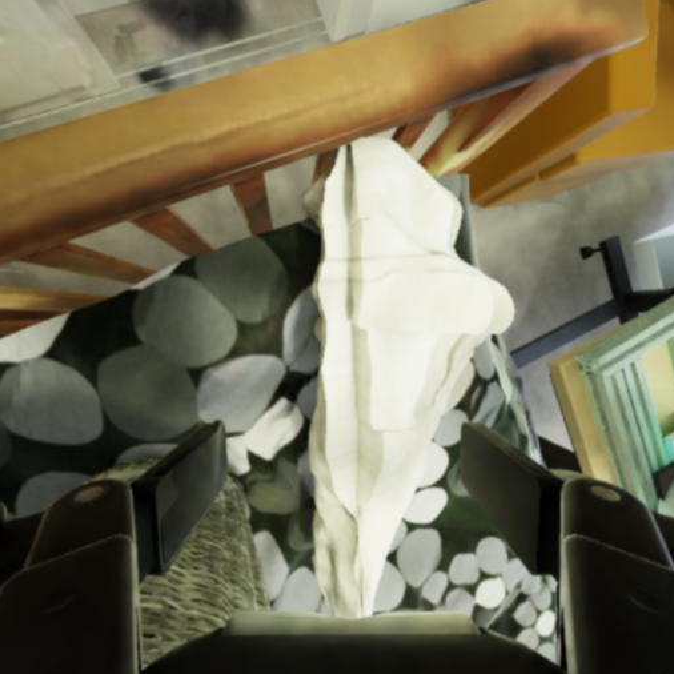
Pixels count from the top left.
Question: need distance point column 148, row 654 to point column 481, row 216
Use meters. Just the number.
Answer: 1.488

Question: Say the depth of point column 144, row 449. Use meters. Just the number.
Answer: 0.302

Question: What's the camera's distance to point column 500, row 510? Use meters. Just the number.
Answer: 0.073

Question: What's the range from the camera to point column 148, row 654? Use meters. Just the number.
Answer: 0.124

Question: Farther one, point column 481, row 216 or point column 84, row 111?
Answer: point column 481, row 216

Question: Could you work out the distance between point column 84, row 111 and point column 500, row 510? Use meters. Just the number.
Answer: 1.487

